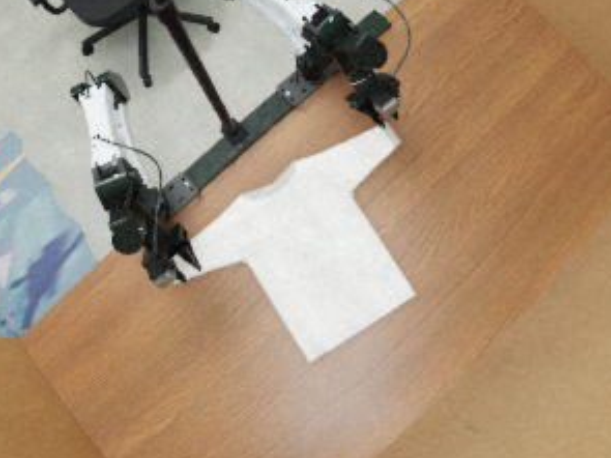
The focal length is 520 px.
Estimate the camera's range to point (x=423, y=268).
3.8 ft
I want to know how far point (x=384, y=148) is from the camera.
4.0 ft
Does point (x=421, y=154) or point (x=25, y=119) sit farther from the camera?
Point (x=25, y=119)
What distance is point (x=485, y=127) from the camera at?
4.0 ft
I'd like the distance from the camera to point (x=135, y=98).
6.8 ft
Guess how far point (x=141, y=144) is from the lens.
6.6 ft
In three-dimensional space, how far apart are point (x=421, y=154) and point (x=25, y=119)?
5.9 ft
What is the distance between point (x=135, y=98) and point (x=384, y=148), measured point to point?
4.3 ft
